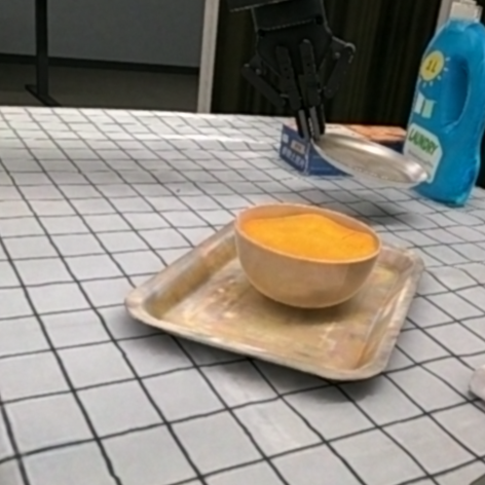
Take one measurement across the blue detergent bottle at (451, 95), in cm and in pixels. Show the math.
Physical size: about 22.2 cm
Edges: (433, 201), (465, 21)
Size in pixels = sqrt((465 - 433)^2 + (201 - 21)^2) = 183 px
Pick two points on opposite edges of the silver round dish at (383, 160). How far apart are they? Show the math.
Physical size: about 13.7 cm
Edges: (311, 142), (425, 179)
Size in pixels = sqrt((425 - 311)^2 + (179 - 142)^2) = 120 px
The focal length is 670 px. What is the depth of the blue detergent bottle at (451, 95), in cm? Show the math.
Distance from the camera = focal length * physical size / size in pixels = 670 * 22.2 / 183 = 81.3 cm
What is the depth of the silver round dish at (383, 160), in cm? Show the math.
Distance from the camera = focal length * physical size / size in pixels = 670 * 13.7 / 120 = 76.5 cm
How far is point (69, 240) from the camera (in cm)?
57.6
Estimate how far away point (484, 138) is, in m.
1.314
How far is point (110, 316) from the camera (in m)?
0.467
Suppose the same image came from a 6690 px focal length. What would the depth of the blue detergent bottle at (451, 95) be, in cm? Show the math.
Distance from the camera = focal length * physical size / size in pixels = 6690 * 22.2 / 183 = 811.6 cm
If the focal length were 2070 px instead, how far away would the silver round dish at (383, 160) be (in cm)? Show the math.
Distance from the camera = focal length * physical size / size in pixels = 2070 * 13.7 / 120 = 236.3 cm
